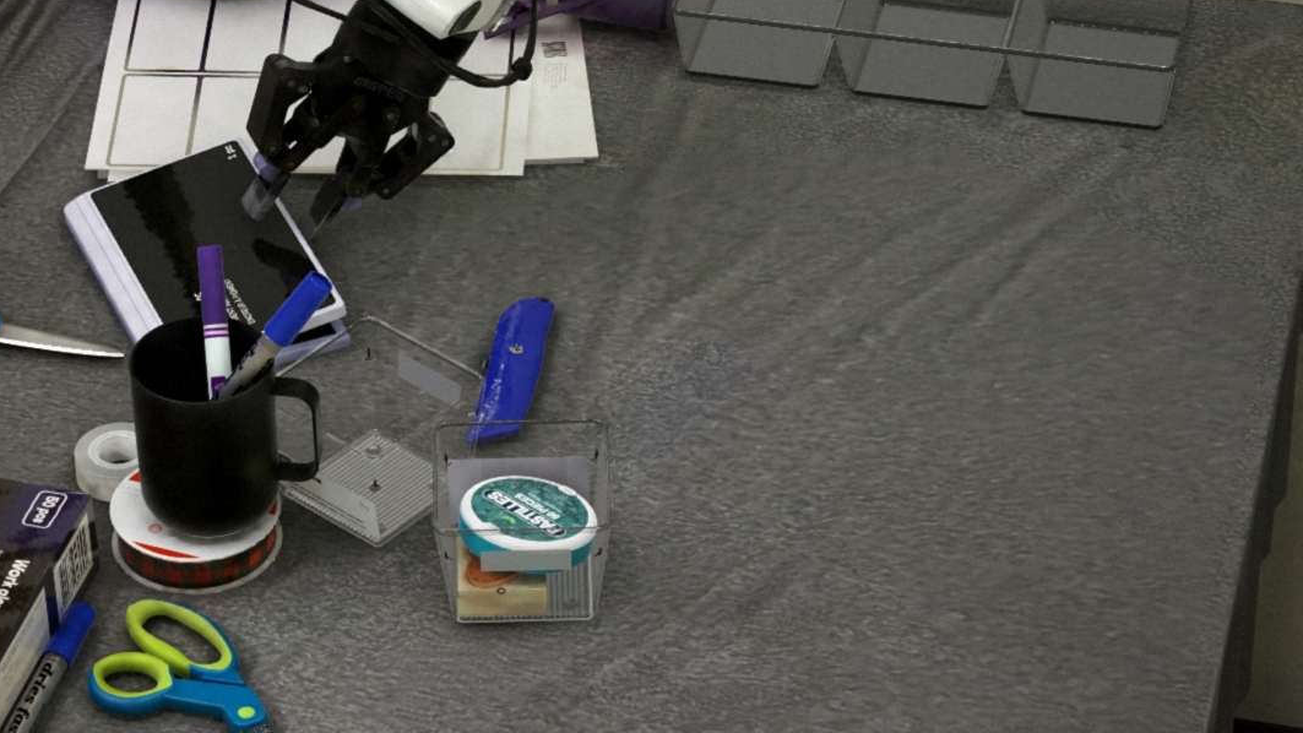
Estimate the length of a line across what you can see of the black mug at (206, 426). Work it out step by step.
Real span ≈ 10.7 cm
Edges: (134, 433), (320, 415)
Span in pixels = √((320 − 134)² + (433 − 415)²) = 187 px
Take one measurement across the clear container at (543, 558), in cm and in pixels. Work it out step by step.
Real span ≈ 11.8 cm
Edges: (519, 420), (525, 621)
Span in pixels = √((525 − 519)² + (621 − 420)²) = 201 px
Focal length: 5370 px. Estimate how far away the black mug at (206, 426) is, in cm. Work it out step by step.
Depth = focal length × real span / span in pixels = 5370 × 10.7 / 187 = 307.3 cm
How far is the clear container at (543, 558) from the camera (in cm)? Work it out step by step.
Depth = focal length × real span / span in pixels = 5370 × 11.8 / 201 = 315.3 cm
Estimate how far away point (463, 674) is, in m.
3.02
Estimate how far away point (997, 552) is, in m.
3.10
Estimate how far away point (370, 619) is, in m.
3.06
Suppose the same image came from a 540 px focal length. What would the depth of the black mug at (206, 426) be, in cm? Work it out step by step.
Depth = focal length × real span / span in pixels = 540 × 10.7 / 187 = 30.9 cm
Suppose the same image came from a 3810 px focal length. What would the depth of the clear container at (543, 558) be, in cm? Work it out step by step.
Depth = focal length × real span / span in pixels = 3810 × 11.8 / 201 = 223.7 cm
